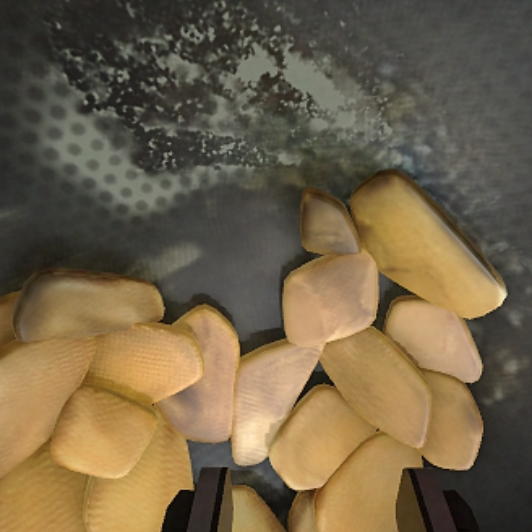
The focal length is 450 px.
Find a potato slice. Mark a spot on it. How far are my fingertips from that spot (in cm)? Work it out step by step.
Where the fingertips would meet: at (316, 504), depth ≈ 11.6 cm
Potato slice: at (344, 284), depth ≈ 17.2 cm
Ahead = object depth - fingertip depth = 17.2 - 11.6 = 5.6 cm
Right of the fingertips ≈ 1.4 cm
Down from the fingertips ≈ -6.2 cm
Distance = sqrt(ahead^2 + right^2 + down^2) = sqrt(5.6^2 + 1.4^2 + (-6.2)^2) = 8.5 cm
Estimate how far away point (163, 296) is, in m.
0.17
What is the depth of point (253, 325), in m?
0.19
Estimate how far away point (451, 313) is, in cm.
17.5
